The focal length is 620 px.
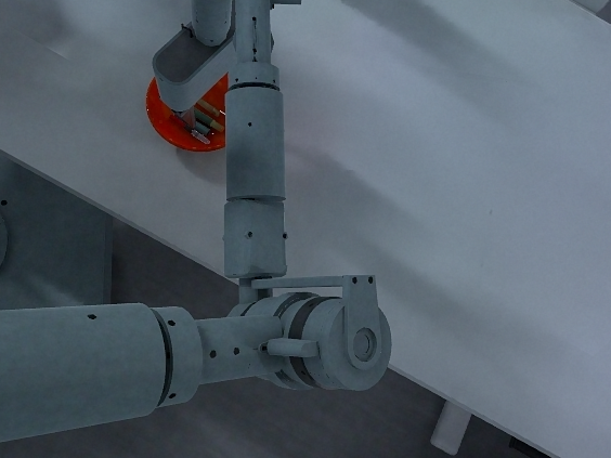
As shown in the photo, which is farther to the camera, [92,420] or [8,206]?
[8,206]

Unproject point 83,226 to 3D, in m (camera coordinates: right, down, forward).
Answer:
(-0.470, -0.005, 1.319)

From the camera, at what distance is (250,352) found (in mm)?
441

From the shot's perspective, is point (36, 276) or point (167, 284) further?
point (167, 284)

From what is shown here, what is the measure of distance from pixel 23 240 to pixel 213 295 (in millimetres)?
537

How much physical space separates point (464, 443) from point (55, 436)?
104.9 centimetres

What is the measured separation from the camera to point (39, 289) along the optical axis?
4.140 ft

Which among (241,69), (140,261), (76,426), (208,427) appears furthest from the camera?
(140,261)

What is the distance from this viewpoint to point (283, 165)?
54.8 cm

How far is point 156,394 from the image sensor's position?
383 millimetres

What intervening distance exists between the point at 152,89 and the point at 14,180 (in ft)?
1.933

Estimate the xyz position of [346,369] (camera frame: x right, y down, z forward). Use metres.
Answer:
(0.029, 0.099, 0.434)

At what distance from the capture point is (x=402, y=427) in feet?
5.439

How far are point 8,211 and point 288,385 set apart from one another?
103.4cm

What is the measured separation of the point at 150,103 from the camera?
2.925ft

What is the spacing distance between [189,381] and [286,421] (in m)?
1.272

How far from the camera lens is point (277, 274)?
1.789ft

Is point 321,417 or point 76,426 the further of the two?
point 321,417

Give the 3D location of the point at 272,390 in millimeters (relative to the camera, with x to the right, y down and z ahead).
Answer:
(-87, 424, 1626)

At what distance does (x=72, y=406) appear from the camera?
0.350 m

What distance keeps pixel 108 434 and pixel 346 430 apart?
1.959 ft

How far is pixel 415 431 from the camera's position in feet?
5.448

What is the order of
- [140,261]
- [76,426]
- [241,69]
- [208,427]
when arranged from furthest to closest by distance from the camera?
1. [140,261]
2. [208,427]
3. [241,69]
4. [76,426]
